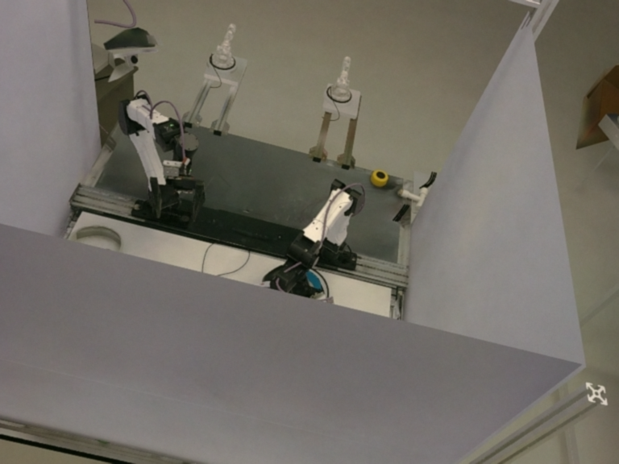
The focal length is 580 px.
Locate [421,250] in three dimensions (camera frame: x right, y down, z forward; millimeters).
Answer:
(390, 66, 2027)

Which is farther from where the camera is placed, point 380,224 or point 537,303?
point 380,224

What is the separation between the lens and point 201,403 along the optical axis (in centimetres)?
124.5

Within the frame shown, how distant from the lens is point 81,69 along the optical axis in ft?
5.99

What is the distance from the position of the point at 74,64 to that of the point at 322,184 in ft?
3.24

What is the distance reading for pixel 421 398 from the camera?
1068 mm

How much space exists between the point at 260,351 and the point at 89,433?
774 mm

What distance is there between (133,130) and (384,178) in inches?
39.23

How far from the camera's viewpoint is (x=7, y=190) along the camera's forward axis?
5.014 ft

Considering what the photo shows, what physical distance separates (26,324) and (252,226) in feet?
3.55

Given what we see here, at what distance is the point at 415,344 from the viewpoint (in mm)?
926

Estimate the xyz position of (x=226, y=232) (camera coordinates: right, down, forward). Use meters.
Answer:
(-0.293, 0.001, 2.056)

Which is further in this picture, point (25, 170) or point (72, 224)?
point (72, 224)

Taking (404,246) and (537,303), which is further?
(404,246)

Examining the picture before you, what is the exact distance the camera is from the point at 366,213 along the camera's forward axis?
2.25 m

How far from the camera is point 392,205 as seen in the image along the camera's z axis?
7.551ft

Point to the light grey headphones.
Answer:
(104,231)

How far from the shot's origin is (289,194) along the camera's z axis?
222.7cm
